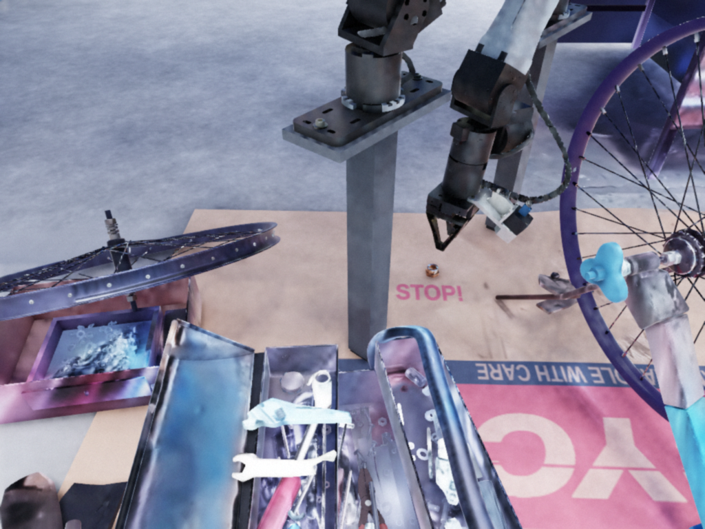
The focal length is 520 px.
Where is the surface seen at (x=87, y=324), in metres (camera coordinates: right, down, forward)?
(-0.436, 0.099, 0.857)

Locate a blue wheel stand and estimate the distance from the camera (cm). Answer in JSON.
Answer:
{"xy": [656, 313], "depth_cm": 58.0}

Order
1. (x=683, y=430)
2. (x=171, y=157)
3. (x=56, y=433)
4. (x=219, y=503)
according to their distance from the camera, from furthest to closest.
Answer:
(x=171, y=157) > (x=56, y=433) > (x=683, y=430) > (x=219, y=503)

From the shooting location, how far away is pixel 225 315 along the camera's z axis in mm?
943

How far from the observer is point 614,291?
1.852 ft

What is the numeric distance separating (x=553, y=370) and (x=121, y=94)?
5.209ft

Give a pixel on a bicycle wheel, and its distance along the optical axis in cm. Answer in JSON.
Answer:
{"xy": [223, 256], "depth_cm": 69.0}

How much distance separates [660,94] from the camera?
5.617 feet

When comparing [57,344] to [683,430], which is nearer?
[683,430]

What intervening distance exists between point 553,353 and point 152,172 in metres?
1.047

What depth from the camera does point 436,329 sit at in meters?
0.916

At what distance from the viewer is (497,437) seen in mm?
755

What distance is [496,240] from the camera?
1.111 meters

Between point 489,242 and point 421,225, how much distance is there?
0.501 ft

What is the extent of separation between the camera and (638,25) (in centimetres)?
200.8

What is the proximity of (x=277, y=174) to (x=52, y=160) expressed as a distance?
0.613 meters

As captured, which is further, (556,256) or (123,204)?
(123,204)

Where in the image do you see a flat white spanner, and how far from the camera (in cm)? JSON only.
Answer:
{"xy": [251, 461], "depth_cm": 57.4}

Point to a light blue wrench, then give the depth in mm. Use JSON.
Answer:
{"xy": [279, 410], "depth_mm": 616}

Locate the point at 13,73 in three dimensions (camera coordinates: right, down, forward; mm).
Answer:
(-1218, -686, 1870)

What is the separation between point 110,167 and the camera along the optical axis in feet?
4.473
